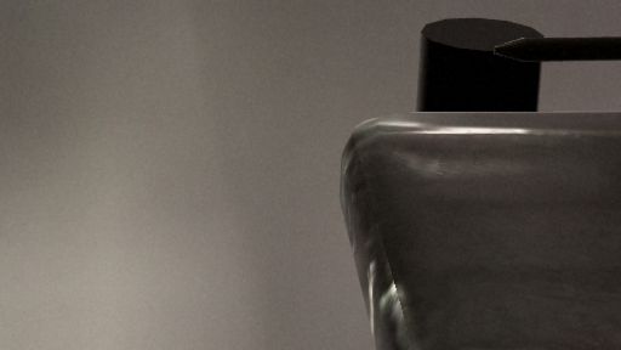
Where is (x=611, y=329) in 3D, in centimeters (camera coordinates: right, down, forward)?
(7.1, 3.6, 57.8)

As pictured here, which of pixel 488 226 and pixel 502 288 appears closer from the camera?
pixel 502 288

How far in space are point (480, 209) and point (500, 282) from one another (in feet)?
0.175

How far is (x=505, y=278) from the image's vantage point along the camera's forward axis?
606 mm

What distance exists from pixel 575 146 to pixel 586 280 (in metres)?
0.108

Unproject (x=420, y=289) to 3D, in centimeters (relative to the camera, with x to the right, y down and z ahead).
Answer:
(2.7, 2.8, 59.9)

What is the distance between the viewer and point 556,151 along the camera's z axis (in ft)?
2.312

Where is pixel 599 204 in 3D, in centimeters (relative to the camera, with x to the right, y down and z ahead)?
(7.8, 0.8, 66.2)

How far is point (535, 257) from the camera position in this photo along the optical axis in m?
0.622

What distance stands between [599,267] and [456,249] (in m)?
0.037

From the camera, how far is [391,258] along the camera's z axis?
62.4 cm

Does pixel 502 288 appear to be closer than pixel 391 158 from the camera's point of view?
Yes

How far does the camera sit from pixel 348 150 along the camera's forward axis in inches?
28.25

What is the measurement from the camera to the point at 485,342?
56.7 centimetres

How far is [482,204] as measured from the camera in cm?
65.8

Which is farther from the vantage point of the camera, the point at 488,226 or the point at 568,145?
the point at 568,145

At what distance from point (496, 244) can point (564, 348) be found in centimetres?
6.8

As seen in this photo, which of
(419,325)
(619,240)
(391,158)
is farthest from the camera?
(391,158)

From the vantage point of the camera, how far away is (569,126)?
2.387 ft

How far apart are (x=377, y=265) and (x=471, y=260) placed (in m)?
0.027

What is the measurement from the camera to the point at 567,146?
0.710 m

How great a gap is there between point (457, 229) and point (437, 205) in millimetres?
18

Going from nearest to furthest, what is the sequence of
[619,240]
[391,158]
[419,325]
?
[419,325] < [619,240] < [391,158]
